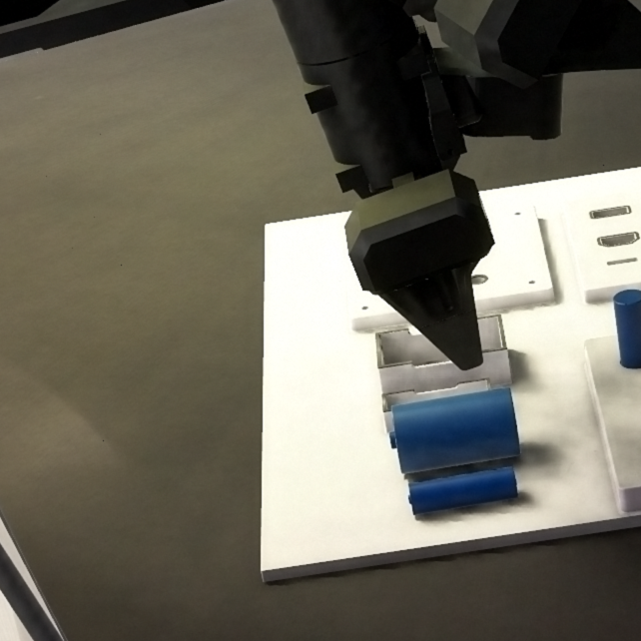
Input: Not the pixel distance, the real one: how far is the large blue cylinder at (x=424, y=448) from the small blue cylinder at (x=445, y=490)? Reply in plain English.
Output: Close to 0.1 ft.
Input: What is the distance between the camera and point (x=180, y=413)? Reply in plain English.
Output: The camera is 4.4 ft from point (x=180, y=413).
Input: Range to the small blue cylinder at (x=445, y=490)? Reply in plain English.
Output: I'd say 3.9 ft.
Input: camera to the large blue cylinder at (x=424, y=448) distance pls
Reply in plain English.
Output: About 4.0 ft from the camera.
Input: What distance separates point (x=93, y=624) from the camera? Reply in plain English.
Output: Point (x=93, y=624) sits about 3.8 ft away.
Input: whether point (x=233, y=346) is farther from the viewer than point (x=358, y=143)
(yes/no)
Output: Yes
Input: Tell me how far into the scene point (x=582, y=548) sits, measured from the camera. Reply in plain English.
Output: Roughly 3.8 ft.
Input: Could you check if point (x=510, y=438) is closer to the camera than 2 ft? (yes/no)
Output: No
